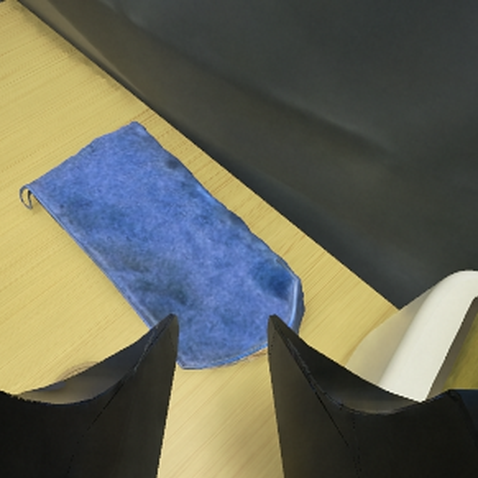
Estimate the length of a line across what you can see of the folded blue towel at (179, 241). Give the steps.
Real size ≈ 16.8 cm
Opposite edges: (123, 296), (221, 202)
Size in pixels = √((221 − 123)² + (296 − 202)²) = 136 px
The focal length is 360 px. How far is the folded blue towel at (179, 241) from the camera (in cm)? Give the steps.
Depth = focal length × real size ÷ size in pixels = 360 × 16.8 ÷ 136 = 44.5 cm
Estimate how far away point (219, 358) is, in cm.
40.5
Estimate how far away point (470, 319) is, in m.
0.264
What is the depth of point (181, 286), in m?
0.439
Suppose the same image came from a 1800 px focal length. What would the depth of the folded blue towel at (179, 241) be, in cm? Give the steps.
Depth = focal length × real size ÷ size in pixels = 1800 × 16.8 ÷ 136 = 222.4 cm
